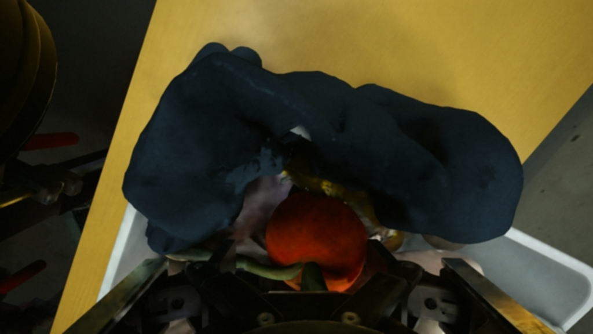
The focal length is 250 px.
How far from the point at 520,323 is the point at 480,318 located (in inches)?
0.59

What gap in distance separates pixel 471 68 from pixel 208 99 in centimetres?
28.5

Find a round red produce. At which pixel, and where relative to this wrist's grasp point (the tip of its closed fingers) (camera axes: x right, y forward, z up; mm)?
(320, 233), offset (11, -26, 16)

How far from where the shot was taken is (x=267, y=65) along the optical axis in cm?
27.4

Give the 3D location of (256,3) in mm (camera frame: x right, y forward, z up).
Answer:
(-41, 257, 168)

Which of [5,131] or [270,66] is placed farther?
[270,66]

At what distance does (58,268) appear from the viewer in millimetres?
1287

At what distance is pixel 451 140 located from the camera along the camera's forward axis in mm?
139

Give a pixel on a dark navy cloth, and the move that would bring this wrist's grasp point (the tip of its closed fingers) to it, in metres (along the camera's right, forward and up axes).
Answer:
(204, 106), offset (-0.050, -0.051, 0.087)

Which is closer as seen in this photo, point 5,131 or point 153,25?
point 5,131

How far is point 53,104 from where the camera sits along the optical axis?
103.7cm

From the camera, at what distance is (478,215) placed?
0.454ft

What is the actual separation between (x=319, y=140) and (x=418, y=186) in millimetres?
56

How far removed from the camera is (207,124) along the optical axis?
136 mm

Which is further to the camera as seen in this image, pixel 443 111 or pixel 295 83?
pixel 443 111

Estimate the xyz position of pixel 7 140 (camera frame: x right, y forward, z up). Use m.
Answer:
(-0.018, 0.016, 0.002)

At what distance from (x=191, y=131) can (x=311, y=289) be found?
0.111m

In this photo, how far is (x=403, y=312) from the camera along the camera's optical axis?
97 millimetres

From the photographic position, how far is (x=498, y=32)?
259 mm
